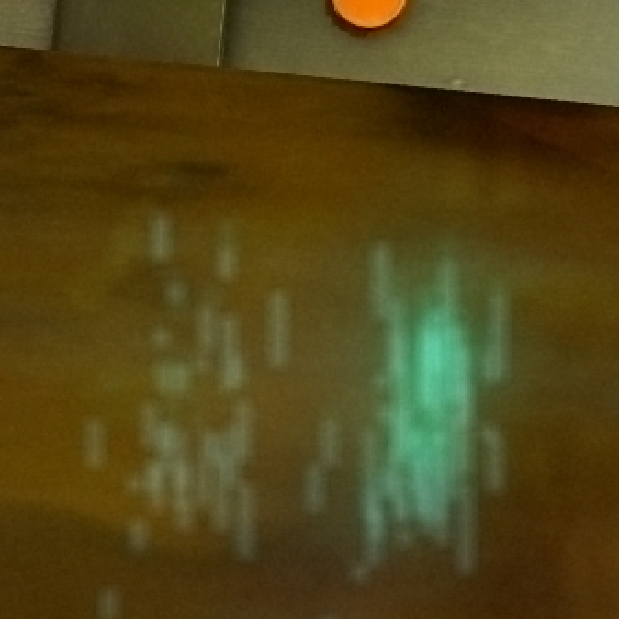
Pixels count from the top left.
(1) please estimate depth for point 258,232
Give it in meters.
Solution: 0.381 metres.
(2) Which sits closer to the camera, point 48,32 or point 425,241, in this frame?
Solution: Point 425,241.
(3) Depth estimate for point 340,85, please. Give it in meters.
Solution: 0.452 metres.
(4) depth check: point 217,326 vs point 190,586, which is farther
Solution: Point 217,326.
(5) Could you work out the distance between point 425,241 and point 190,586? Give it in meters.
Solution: 0.139 metres.
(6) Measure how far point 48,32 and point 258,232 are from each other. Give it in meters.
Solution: 0.259 metres.
